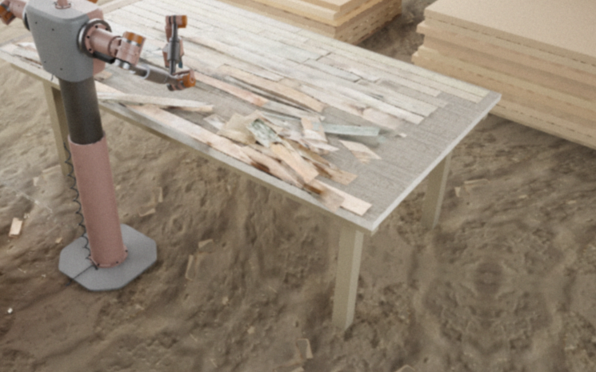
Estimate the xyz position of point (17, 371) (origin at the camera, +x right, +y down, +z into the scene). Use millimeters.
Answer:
(-1308, 865, 3147)

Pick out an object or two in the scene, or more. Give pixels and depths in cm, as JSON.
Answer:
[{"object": "long pale plank", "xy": [138, 98], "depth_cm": 335.6}]

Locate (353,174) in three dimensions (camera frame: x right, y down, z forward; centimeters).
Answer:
(24.2, -5.3, 295.3)

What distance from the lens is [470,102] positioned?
352.0 centimetres

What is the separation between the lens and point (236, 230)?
399.3 cm

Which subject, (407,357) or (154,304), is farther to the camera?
(154,304)

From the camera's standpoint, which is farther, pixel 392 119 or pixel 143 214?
pixel 143 214

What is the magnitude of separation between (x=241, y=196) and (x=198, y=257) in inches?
23.63

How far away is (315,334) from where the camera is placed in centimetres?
338.7

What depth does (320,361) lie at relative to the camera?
3254mm

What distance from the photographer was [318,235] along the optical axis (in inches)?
156.84

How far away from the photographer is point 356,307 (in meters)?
3.538

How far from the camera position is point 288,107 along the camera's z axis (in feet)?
11.106

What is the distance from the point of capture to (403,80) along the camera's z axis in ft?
12.058

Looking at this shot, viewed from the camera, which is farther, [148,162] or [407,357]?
[148,162]

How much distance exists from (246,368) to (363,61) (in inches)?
71.36

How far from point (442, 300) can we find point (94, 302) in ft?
6.025

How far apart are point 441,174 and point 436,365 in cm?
109.5
